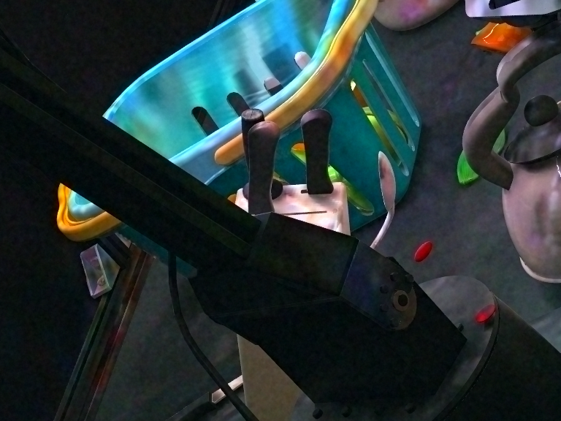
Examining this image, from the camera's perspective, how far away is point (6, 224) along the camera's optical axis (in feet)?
4.864

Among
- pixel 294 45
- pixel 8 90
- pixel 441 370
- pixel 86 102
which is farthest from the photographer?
pixel 86 102

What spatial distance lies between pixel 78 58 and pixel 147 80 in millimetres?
190

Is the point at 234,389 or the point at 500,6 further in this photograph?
the point at 234,389

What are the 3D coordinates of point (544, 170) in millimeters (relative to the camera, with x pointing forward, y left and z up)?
(1091, -146, 22)

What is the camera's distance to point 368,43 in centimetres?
136.0

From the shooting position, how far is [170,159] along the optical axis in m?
1.314

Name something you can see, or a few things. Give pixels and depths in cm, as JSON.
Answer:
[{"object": "knife", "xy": [315, 134], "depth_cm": 114.4}, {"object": "spoon", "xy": [390, 184], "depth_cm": 116.8}]

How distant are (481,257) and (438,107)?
0.225 meters

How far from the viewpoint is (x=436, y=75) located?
1467 millimetres

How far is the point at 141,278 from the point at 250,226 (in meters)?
0.686

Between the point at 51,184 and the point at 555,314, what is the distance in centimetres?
58.7

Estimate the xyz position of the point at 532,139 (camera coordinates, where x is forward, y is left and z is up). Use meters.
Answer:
(1.093, -0.139, 0.039)

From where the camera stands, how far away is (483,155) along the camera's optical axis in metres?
1.107

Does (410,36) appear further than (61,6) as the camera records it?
No

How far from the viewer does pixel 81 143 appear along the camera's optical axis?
2.703ft

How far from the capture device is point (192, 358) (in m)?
1.391

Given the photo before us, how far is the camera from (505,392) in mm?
893
